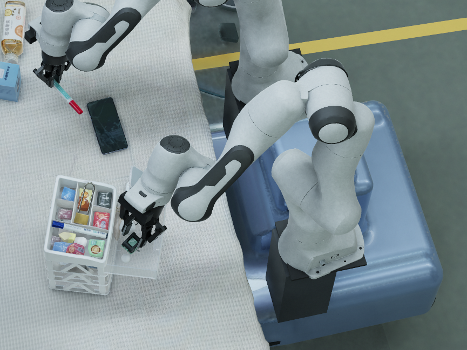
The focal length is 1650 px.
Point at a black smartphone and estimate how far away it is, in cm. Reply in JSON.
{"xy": [106, 115], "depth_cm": 451.5}
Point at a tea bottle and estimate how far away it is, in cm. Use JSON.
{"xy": [12, 46], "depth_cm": 456.7}
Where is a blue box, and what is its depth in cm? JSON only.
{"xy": [10, 73], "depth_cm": 449.5}
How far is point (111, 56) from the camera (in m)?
4.607
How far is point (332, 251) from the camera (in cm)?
424.1
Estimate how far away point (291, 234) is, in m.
4.199
